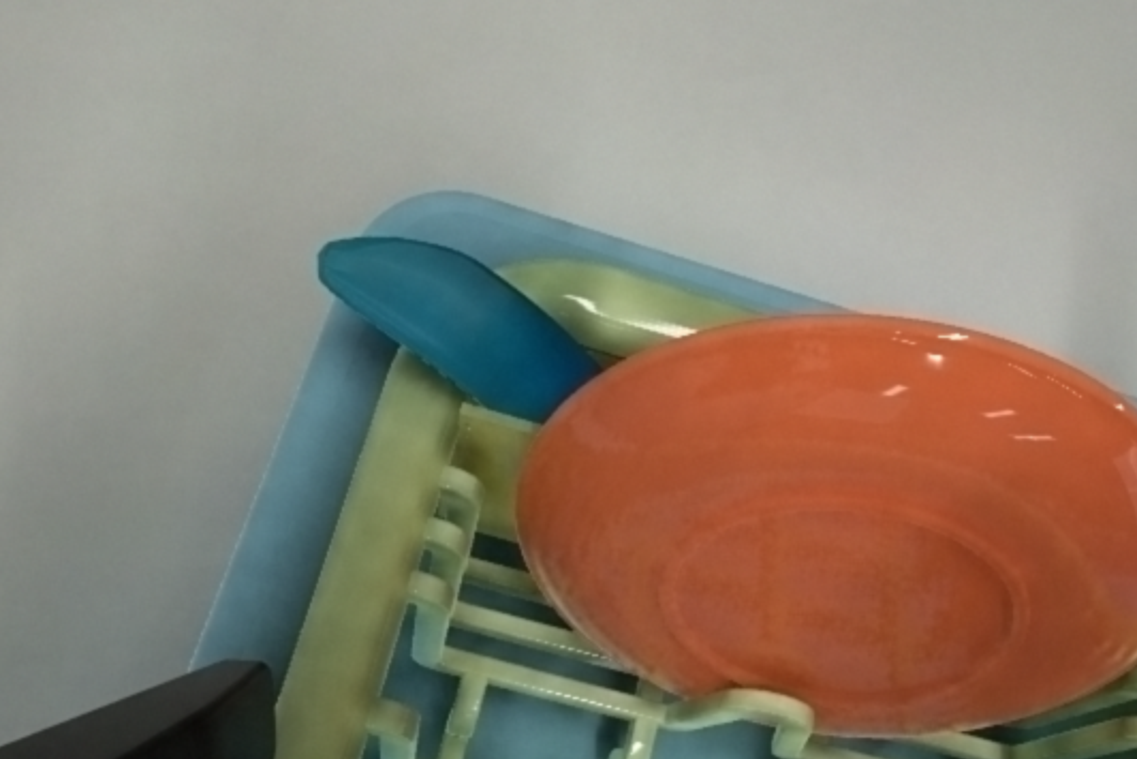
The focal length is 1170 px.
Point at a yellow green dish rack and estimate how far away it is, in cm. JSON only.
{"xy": [315, 715], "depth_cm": 14.9}
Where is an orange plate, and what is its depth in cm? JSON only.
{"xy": [999, 471], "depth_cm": 14.2}
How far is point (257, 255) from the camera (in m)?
0.29
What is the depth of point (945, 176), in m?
0.34
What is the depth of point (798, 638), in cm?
17.6
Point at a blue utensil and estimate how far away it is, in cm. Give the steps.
Position in the image: (501, 323)
Endpoints: (424, 361), (491, 270)
Size in pixels = √((491 − 424)² + (361 − 270)²) = 113 px
True size ≈ 1.6 cm
Depth = focal length × true size ÷ size in pixels = 1170 × 1.6 ÷ 113 = 16.6 cm
